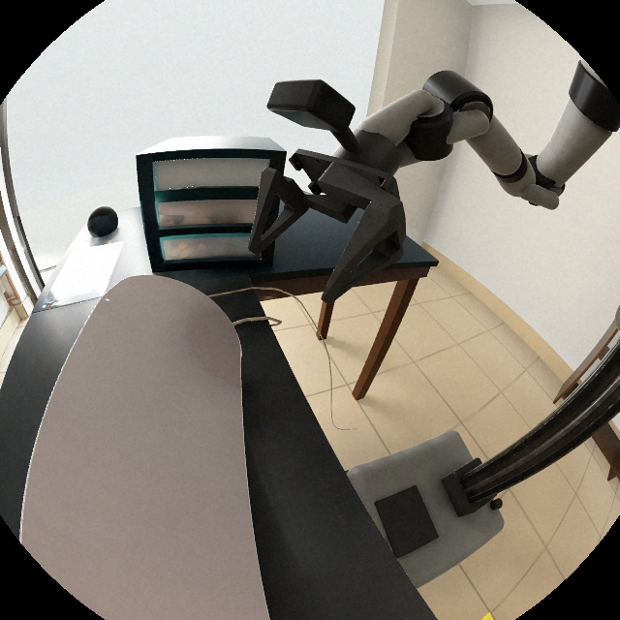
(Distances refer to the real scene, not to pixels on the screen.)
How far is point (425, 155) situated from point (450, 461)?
903 millimetres

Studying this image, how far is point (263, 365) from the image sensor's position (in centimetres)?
29.3

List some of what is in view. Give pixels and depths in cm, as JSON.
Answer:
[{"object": "clear sleeve", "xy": [92, 264], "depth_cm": 39.7}]

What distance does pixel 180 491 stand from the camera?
0.111m

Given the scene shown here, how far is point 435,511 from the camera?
0.541 m

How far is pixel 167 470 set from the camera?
0.116m

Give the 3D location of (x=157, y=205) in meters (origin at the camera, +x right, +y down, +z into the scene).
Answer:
(-0.248, -0.169, 0.341)

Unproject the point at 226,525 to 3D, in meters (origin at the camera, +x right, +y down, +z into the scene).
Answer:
(-0.051, 0.130, 0.110)

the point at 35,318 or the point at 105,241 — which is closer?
the point at 35,318

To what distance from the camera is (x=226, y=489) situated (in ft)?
0.427

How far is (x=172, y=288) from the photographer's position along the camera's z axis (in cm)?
23.4

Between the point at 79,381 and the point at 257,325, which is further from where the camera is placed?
the point at 257,325

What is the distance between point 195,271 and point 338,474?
1.303 feet

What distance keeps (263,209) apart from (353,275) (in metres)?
0.099

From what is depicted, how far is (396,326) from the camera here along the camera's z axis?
2.685 ft

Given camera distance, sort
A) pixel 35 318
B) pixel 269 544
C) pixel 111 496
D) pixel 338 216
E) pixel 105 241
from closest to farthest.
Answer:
pixel 111 496, pixel 269 544, pixel 338 216, pixel 35 318, pixel 105 241

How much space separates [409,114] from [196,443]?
0.300 meters

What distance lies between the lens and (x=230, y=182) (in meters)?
0.355
